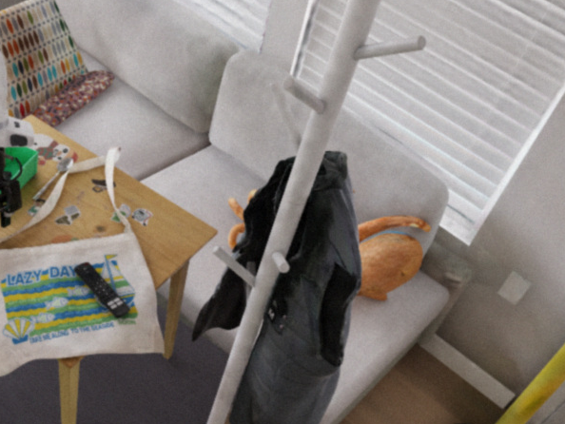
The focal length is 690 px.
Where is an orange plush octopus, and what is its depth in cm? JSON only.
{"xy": [383, 256], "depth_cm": 199.5}
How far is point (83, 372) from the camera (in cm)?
192.1
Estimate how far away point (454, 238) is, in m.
2.367
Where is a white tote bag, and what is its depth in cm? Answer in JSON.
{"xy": [23, 281], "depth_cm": 143.0}
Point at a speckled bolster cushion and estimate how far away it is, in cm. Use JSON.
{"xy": [67, 99], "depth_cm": 258.1}
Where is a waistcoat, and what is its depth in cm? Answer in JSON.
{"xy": [273, 414], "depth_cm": 142.2}
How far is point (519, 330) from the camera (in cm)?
237.4
